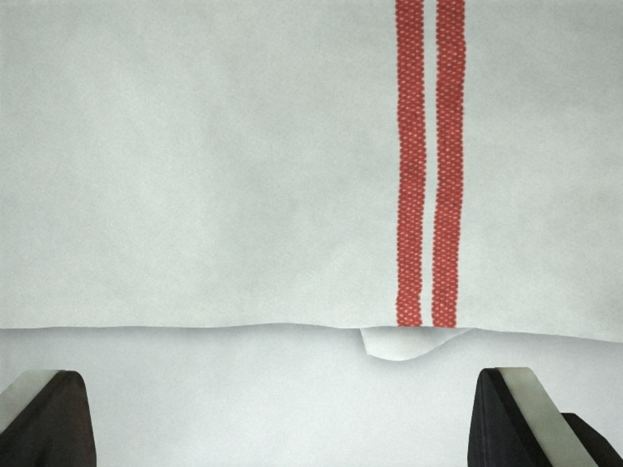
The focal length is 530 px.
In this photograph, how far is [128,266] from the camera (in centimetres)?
23.4

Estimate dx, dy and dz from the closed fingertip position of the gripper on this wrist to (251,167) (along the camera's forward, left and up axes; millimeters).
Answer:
(120, 18, 52)

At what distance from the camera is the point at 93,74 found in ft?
0.676

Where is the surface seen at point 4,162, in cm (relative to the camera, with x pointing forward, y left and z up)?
(22.4, 13.0, 3.0)

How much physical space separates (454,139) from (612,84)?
5.9 centimetres

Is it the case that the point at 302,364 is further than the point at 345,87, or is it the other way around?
the point at 302,364

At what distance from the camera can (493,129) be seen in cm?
19.9

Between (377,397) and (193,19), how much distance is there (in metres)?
0.180

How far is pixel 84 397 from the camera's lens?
78mm

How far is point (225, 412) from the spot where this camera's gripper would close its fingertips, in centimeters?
18.7

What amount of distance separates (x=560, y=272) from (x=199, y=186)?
5.66 inches

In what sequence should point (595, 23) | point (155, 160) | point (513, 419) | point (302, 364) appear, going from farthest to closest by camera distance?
point (302, 364)
point (155, 160)
point (595, 23)
point (513, 419)

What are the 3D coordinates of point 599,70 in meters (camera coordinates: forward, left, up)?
(0.191, -0.104, 0.059)

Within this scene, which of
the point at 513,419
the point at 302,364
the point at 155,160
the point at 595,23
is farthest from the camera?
the point at 302,364

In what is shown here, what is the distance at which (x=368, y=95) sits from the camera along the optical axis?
196mm

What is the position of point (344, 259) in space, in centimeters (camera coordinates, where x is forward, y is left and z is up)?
(21.8, -1.4, -1.1)

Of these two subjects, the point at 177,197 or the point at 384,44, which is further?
the point at 177,197

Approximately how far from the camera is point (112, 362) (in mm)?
255

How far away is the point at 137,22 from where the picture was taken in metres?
0.194

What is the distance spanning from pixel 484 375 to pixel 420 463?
0.206 m

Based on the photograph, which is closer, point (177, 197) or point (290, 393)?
point (177, 197)

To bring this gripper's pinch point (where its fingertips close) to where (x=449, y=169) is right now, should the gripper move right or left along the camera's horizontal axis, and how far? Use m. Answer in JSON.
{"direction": "right", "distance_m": 0.058}

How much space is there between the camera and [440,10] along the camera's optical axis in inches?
7.38

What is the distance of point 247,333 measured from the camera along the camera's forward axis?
0.243 metres

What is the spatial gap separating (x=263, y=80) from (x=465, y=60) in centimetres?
7.4

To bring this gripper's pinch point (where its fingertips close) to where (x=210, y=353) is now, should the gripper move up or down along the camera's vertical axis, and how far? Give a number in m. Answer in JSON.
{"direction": "down", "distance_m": 0.030}

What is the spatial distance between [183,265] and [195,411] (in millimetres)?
80
